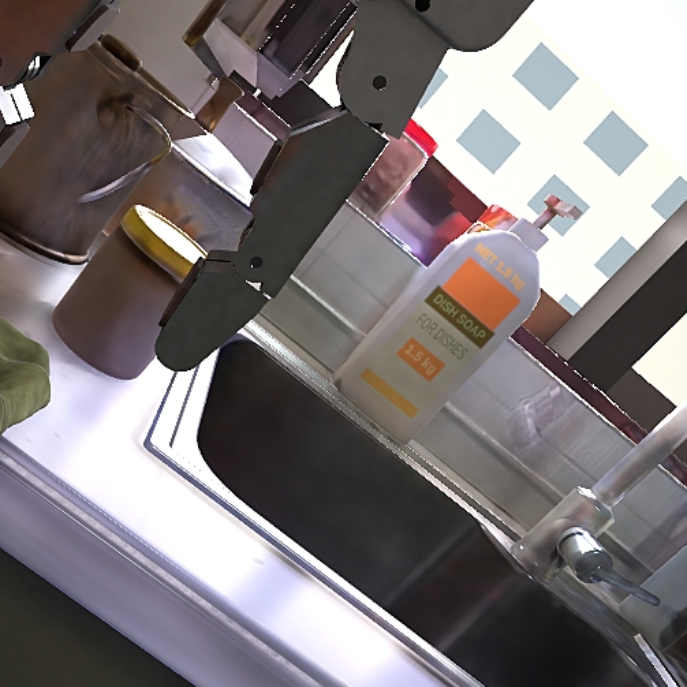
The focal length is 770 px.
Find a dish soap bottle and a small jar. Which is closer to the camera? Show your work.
Dish soap bottle: at (414, 340), depth ≈ 81.2 cm
Small jar: at (115, 286), depth ≈ 43.2 cm
Comparison: 43.2 < 81.2
Closer: small jar
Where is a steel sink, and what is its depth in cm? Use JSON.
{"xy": [324, 475], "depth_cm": 81.6}
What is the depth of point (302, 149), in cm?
28.6
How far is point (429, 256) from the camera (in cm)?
95.9
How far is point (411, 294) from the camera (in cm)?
82.3
